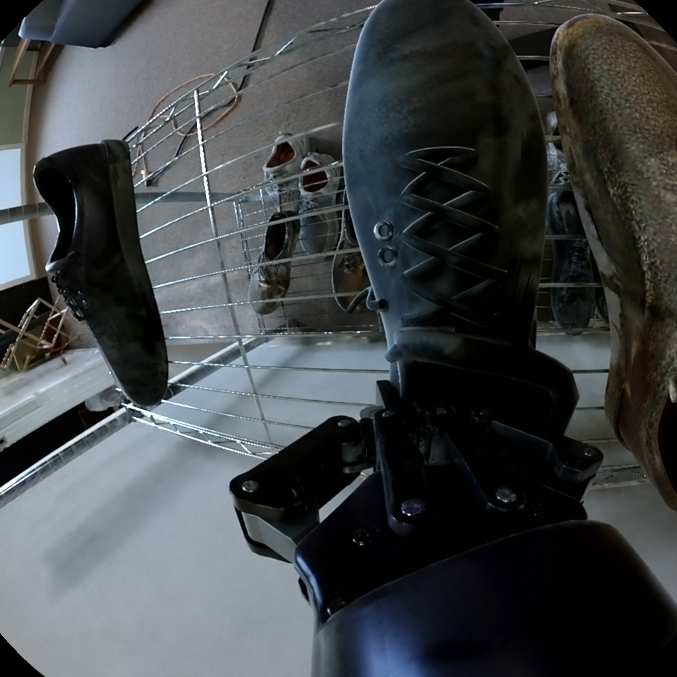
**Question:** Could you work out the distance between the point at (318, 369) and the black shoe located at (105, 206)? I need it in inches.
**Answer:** 10.9 inches

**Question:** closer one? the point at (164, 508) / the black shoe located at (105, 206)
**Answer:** the black shoe located at (105, 206)

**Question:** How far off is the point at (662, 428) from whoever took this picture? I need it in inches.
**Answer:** 4.6 inches

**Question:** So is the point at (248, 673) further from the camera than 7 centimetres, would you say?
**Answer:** yes

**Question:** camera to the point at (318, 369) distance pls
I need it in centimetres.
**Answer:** 24.7 centimetres

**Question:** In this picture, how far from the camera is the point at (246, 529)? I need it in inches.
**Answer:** 3.4 inches

